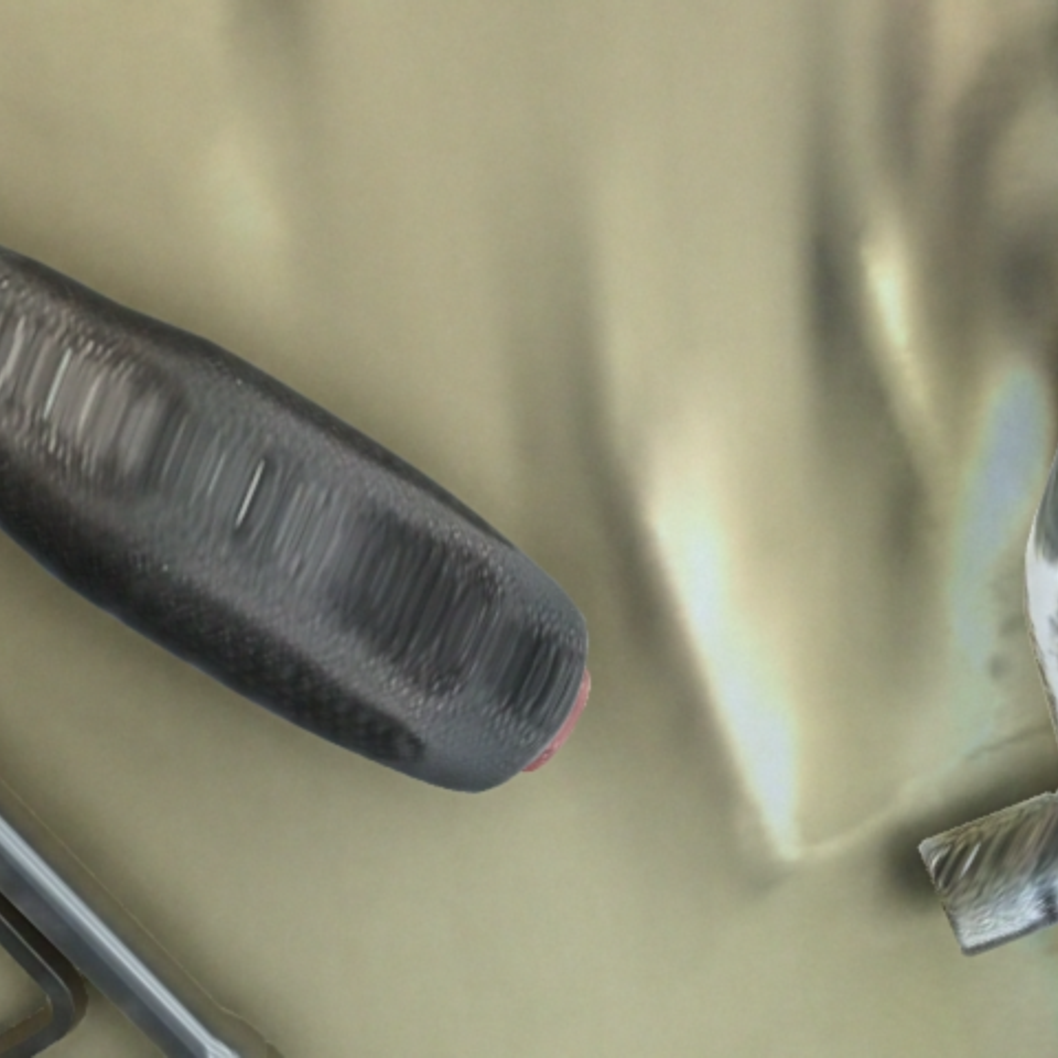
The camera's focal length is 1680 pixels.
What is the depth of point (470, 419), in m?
0.196
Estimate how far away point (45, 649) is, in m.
0.205
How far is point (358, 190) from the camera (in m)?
0.184
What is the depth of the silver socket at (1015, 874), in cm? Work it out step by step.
Physical size: about 1.6 cm
Edges: (992, 813), (1037, 931)
Apparent size = sqrt((1037 - 992)^2 + (931 - 813)^2) = 126 px
Distance from the camera = focal length * physical size / apparent size = 1680 * 1.6 / 126 = 21.3 cm
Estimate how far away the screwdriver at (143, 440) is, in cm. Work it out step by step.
Physical size: about 2.9 cm
Edges: (57, 579), (207, 339)
Apparent size = sqrt((207 - 57)^2 + (579 - 339)^2) = 283 px
Distance from the camera = focal length * physical size / apparent size = 1680 * 2.9 / 283 = 17.2 cm
